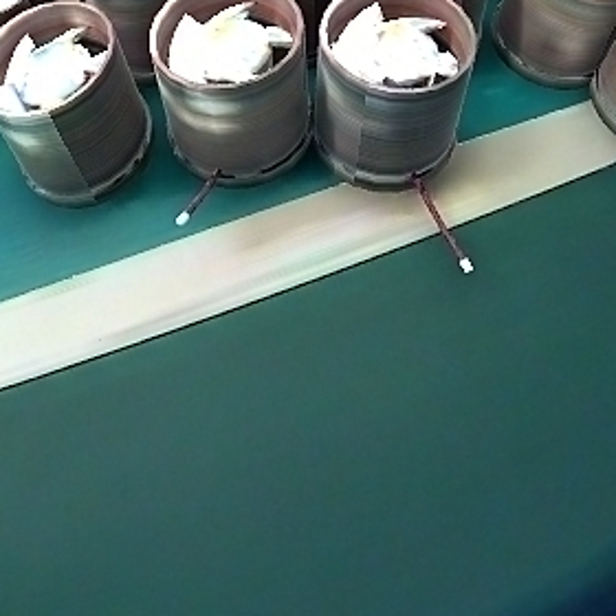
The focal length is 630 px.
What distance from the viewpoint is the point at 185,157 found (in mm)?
251

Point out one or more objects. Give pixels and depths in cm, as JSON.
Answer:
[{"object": "grey-brown cylinder", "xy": [234, 106], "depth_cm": 20.8}]

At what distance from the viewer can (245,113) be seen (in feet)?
0.697

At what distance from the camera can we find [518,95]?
0.885 ft

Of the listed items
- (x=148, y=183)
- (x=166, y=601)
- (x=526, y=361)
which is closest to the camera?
(x=166, y=601)

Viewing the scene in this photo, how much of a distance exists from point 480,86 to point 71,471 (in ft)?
0.791

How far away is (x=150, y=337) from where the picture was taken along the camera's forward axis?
23.4 cm

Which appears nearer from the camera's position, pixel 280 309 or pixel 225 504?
pixel 225 504

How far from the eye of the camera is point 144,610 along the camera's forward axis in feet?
0.671

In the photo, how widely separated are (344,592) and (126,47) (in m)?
0.234

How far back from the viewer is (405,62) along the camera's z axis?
21.3 centimetres

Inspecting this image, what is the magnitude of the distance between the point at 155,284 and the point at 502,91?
0.586 ft

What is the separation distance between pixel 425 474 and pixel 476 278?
8.0cm

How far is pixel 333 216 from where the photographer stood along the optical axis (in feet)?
0.818

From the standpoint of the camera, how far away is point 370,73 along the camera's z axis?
21.1 centimetres

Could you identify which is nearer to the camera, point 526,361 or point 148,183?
point 526,361

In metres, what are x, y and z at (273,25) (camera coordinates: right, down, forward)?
(-0.016, -0.112, 0.234)

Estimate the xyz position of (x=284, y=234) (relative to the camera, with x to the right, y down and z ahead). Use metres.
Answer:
(-0.009, -0.029, 0.247)
